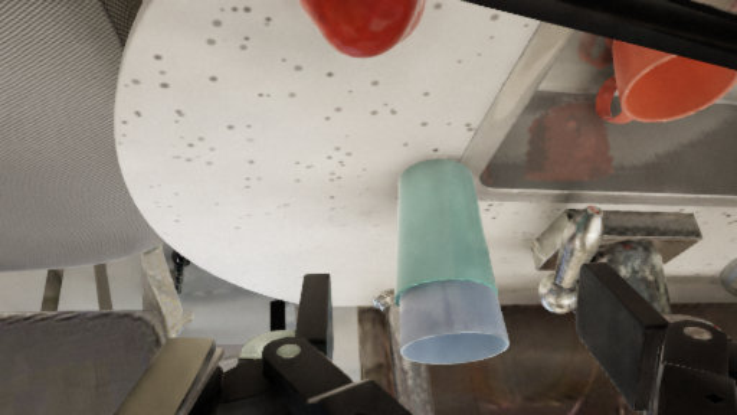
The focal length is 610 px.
straight-line distance pixel (631, 64) to the teal cup at (439, 241) ... 137 millimeters
more distant of pixel (77, 98) / the teal cup at (439, 241) ... pixel (77, 98)
nearer to lens (the blue cup at (436, 327) / pixel (30, 115)) ... the blue cup at (436, 327)
